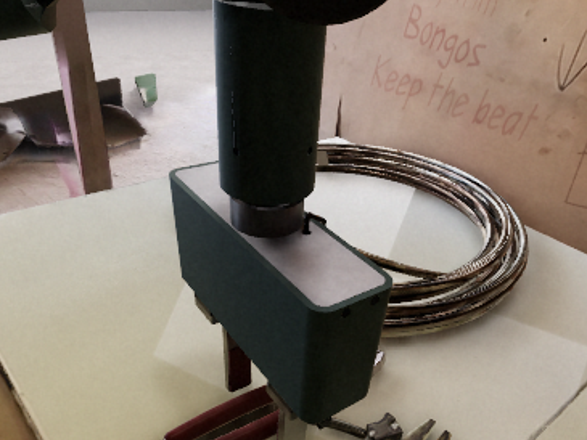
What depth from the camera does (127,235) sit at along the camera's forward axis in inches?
22.03

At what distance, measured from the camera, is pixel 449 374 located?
0.400 m

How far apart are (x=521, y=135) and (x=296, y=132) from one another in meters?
0.473

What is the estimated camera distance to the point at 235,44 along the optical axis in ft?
0.695

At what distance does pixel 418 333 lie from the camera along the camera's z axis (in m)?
0.430

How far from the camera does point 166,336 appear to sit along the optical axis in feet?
1.403

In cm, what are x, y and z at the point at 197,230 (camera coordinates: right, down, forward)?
(-5.3, 0.7, 29.7)

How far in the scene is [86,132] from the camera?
1.574 meters

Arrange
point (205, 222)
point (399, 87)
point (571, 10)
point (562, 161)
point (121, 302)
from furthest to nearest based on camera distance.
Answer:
point (399, 87)
point (562, 161)
point (571, 10)
point (121, 302)
point (205, 222)

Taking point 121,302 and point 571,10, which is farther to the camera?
point 571,10

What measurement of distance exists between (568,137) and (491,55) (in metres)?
0.135

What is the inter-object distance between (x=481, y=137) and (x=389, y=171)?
0.414 ft

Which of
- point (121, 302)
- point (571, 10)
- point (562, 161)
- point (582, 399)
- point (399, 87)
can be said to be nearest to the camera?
point (582, 399)

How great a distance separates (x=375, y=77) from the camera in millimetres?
766

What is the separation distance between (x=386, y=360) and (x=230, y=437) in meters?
0.151

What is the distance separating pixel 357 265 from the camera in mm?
239

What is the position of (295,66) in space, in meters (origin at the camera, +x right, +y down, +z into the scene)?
(0.001, -0.060, 0.214)

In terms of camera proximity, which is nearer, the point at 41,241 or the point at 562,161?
the point at 41,241

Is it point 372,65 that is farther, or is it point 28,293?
point 372,65

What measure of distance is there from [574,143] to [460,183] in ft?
0.477

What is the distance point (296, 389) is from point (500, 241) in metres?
0.330

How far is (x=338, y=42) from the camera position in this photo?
0.805 m

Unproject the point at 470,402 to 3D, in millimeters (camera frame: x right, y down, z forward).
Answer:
(135, 139, 375)
